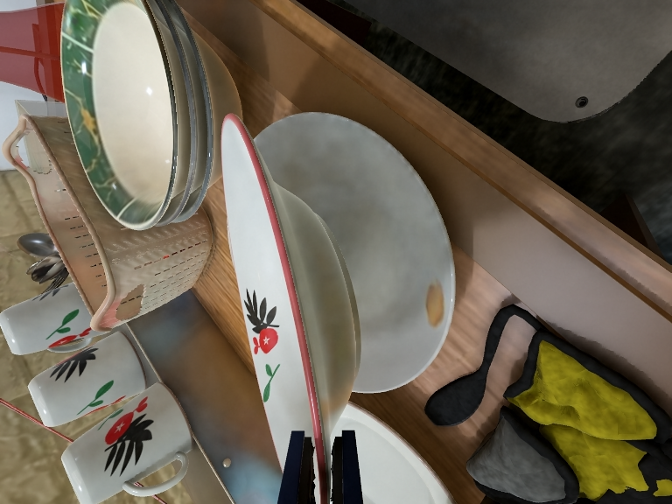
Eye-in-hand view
**So which is further, the rooster mug at (120,456) or pixel (76,283)?**
pixel (76,283)

**Taking depth into account, what's the distance between the rooster plate at (263,221) and the rooster mug at (120,456)? (Unit: cm)**
26.6

**What's the range from the camera to the rooster plate at (263,221)? (Unit: cm)**
20.9

**Which lies at the greater depth: pixel (570,311) or pixel (267,225)?**
pixel (267,225)

**For pixel (224,354) and pixel (399,185), whose distance to the camera is larger?**
pixel (224,354)

**Camera-to-pixel (47,130) range? (Unit: cm)**
30.6

**Can you measure pixel (511,290) to pixel (267,225)? (Unit: cm)**
15.2

**Check whether the distance from the camera to pixel (511,290) exceeds 9cm. Answer yes or no.**
Yes.

